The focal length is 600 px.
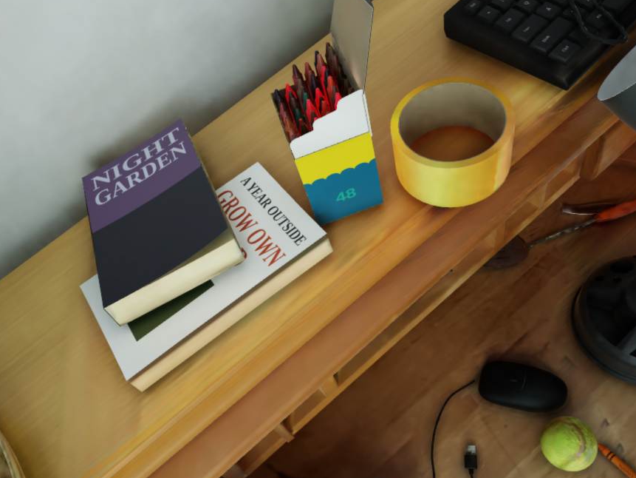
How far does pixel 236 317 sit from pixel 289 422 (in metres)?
0.270

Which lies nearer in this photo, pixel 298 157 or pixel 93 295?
pixel 298 157

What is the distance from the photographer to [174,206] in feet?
1.526

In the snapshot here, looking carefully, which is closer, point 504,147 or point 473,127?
point 504,147

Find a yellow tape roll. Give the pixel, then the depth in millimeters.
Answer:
(447, 178), 437 millimeters

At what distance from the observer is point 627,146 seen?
0.773 metres

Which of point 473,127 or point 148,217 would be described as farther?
point 473,127

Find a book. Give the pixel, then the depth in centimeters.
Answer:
(173,249), 43.5 centimeters

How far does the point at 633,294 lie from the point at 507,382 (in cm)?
18.9

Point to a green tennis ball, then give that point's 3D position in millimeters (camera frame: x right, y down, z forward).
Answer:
(565, 447), at (286, 241, 694)

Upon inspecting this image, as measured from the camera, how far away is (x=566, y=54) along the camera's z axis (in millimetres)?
501

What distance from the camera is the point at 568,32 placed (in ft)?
1.693

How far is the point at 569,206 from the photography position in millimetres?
923

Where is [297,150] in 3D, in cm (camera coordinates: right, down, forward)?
(-1.4, -6.0, 40.8)

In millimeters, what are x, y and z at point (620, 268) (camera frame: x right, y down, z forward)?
(404, 39, 806)

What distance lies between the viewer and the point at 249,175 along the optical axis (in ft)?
1.647

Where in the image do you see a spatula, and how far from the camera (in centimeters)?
[517, 249], 89.6 centimeters

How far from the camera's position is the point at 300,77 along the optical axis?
440 mm

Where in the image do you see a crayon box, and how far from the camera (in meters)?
(344,164), 0.432 meters

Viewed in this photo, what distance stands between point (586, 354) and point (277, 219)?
0.534 m

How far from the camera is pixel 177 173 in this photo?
490 millimetres

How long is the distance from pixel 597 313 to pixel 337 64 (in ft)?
1.902
